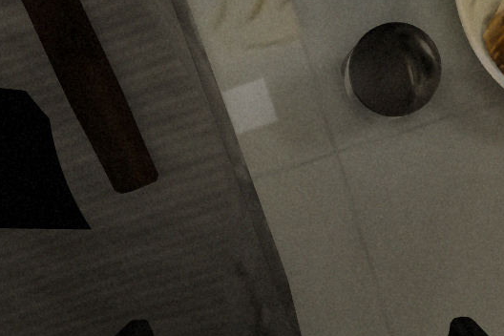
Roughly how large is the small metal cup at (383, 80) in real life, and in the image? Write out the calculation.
Actual size ≈ 6.8 cm
Endpoints: (357, 107), (428, 36)
Size in pixels = sqrt((428 - 357)^2 + (107 - 36)^2) = 100 px
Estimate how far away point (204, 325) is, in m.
0.308
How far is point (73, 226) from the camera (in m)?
0.015
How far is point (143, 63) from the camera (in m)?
0.290
